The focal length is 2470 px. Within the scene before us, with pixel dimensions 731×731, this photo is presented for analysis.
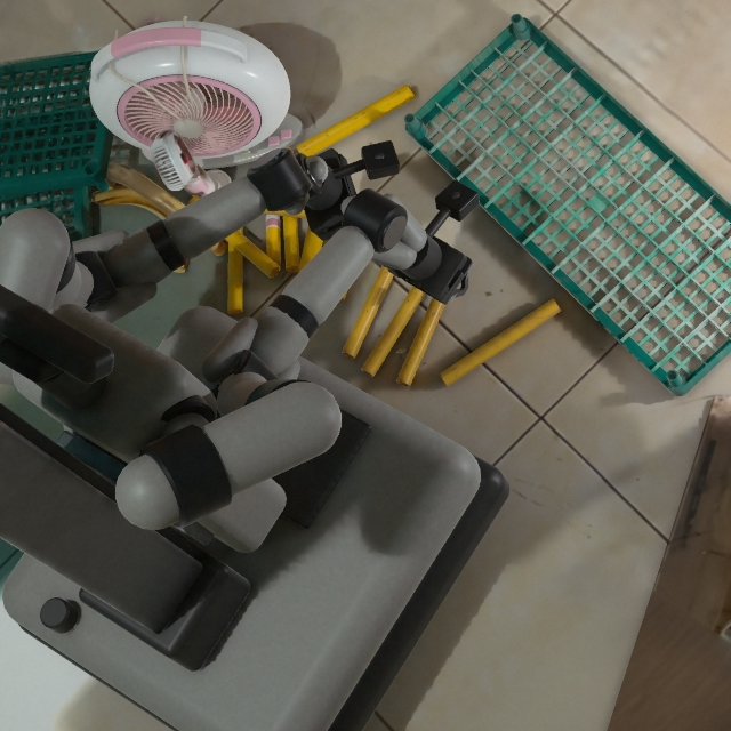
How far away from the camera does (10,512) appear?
255.1 cm

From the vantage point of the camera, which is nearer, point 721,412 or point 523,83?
point 721,412

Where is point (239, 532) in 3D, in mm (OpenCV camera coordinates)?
(-148, 197, 2900)

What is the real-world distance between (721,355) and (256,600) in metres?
0.66

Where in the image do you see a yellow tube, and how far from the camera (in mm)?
(492,350), 3212 mm

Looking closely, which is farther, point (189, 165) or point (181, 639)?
point (189, 165)

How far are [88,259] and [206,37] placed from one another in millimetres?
395

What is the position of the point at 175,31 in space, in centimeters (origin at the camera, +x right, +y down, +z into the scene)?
(-24.9, -43.8, 323.2)

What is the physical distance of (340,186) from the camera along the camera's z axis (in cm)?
318.5

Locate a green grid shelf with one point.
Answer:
(29, 183)

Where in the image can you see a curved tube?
[139, 181]

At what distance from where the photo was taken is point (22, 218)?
2747 mm

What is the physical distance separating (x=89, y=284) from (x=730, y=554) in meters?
0.85

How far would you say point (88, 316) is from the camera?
268.4cm

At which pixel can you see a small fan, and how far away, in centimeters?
(175, 162), 332.1 centimeters

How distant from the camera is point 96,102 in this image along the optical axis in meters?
3.34

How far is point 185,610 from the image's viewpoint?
2926mm

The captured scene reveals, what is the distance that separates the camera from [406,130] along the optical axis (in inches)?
132.35

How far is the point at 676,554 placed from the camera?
9.990 ft

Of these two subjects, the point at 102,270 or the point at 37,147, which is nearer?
the point at 102,270

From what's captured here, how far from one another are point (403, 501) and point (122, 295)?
43.0 cm
